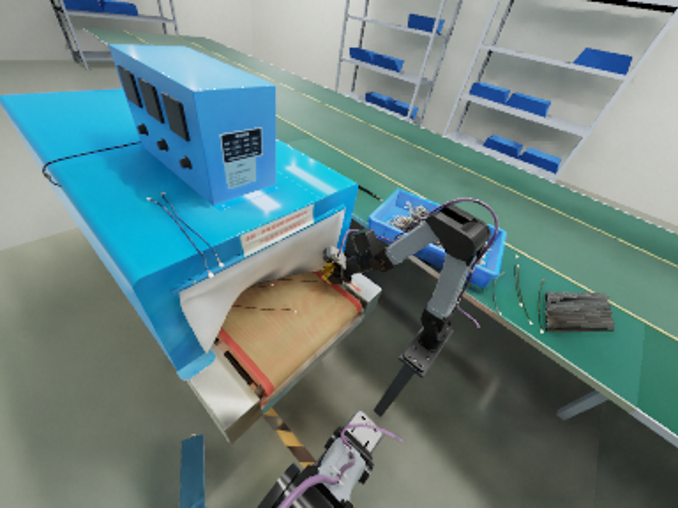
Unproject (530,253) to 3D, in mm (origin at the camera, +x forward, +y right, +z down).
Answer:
(1069, 741, -3)

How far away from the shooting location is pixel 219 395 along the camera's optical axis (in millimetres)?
641

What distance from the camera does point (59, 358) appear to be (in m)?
1.19

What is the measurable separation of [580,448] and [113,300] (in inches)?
92.93

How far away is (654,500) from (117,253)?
6.856 ft

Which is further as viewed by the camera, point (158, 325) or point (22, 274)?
point (22, 274)

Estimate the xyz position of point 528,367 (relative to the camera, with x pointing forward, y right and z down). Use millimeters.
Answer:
(1519, 1043, 626)

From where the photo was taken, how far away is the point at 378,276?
1865mm

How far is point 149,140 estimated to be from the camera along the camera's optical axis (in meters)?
0.72

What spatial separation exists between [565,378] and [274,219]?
1.80 m

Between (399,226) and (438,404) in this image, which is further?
(438,404)

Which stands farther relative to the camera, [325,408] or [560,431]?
[560,431]

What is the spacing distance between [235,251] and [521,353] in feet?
5.61

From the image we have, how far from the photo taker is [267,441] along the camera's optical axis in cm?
108.5

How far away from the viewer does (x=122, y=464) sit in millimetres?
970

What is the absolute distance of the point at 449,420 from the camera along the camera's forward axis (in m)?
1.25

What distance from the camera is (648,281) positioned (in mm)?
1051
